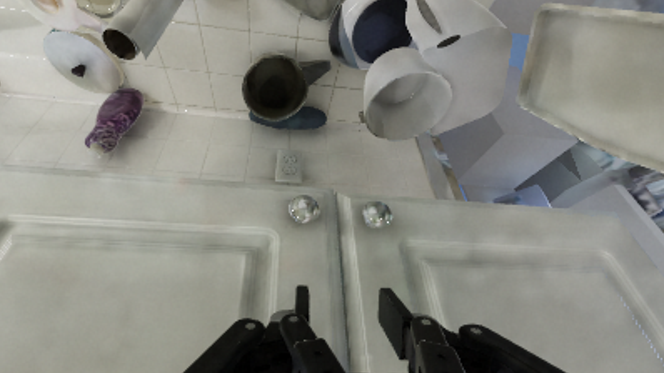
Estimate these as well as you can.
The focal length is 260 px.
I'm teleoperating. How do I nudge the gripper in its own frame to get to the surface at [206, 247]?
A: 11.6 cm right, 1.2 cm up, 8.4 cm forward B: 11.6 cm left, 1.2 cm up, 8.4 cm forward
B
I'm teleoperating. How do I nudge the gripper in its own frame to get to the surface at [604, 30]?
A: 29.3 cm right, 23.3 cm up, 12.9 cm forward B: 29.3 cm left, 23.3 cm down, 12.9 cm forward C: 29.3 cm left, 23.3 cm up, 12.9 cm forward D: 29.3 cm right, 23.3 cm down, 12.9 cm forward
A
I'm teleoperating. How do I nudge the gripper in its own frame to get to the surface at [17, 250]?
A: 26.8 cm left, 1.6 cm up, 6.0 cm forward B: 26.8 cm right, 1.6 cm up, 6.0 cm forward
A
